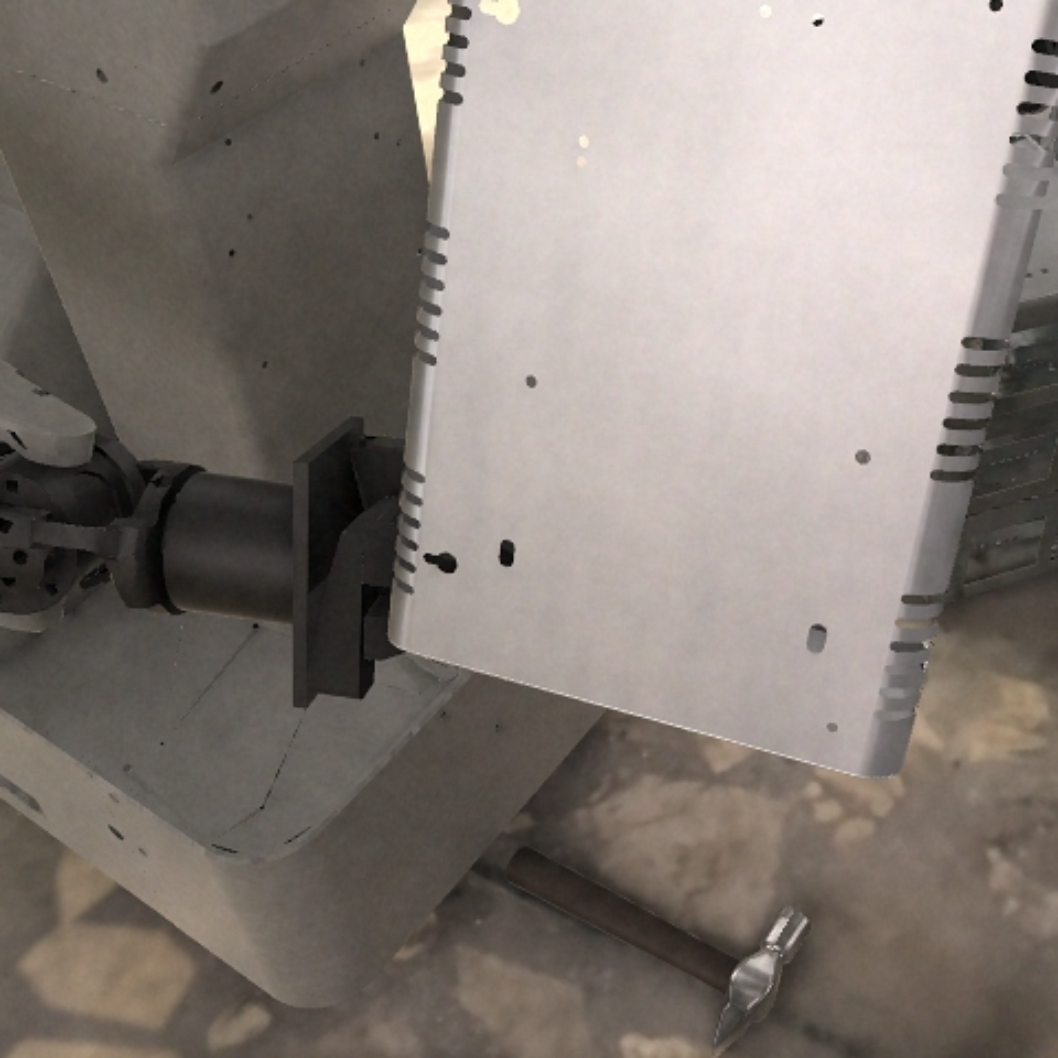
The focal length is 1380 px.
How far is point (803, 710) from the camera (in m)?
0.450
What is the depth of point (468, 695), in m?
0.923
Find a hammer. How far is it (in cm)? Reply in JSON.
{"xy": [752, 997], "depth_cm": 97.2}
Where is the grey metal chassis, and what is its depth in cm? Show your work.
Pixel: (673, 565)
Edge pixels: (426, 253), (993, 393)
Size in the image = √((993 − 426)² + (393 − 253)²) = 584 px
Actual size ≈ 19.4 cm
Depth = focal length × actual size ÷ size in the image = 1380 × 19.4 ÷ 584 = 45.8 cm
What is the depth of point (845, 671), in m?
0.441
